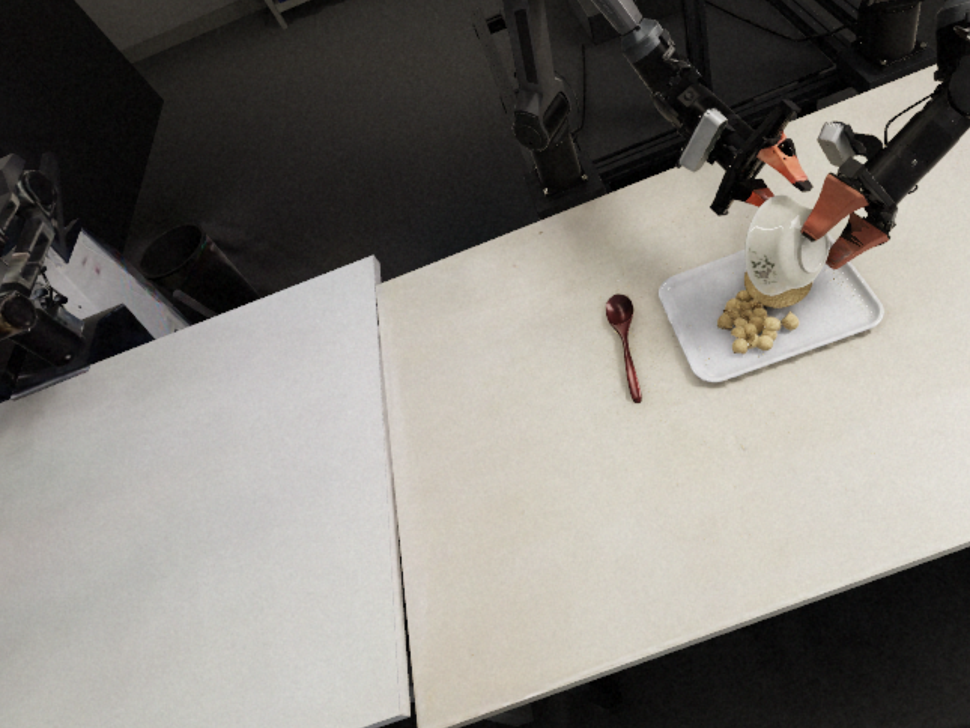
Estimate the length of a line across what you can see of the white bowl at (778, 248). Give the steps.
True span ≈ 11.2 cm
Edges: (758, 288), (808, 208)
Span in the image = √((808 - 758)² + (288 - 208)²) = 94 px
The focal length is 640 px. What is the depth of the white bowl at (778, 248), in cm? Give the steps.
Distance = focal length · true span / span in the image = 640 · 11.2 / 94 = 76.3 cm
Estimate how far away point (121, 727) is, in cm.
77.0
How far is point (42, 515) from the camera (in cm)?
101.3
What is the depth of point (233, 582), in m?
0.846
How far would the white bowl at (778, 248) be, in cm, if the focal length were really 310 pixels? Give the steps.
Distance = focal length · true span / span in the image = 310 · 11.2 / 94 = 36.9 cm
